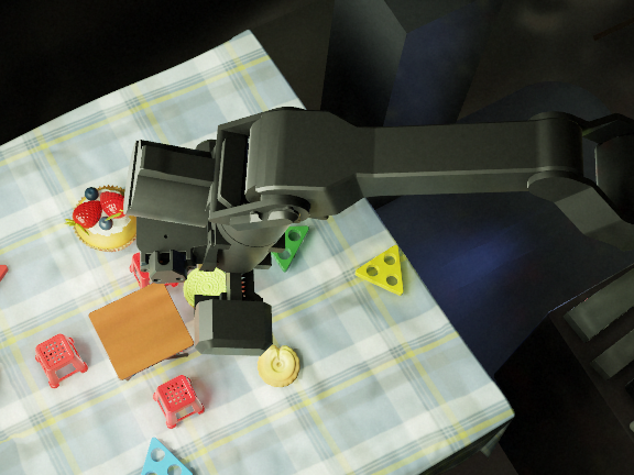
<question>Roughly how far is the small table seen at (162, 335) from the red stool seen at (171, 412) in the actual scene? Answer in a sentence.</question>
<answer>I get 0.072 m.</answer>
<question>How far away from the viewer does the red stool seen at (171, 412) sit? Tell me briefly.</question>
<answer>Approximately 0.981 m.</answer>
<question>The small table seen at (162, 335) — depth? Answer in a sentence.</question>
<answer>I'd say 0.974 m.</answer>
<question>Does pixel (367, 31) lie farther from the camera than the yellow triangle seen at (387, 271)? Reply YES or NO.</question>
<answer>YES</answer>
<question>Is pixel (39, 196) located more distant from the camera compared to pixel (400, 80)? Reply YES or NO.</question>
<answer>NO</answer>
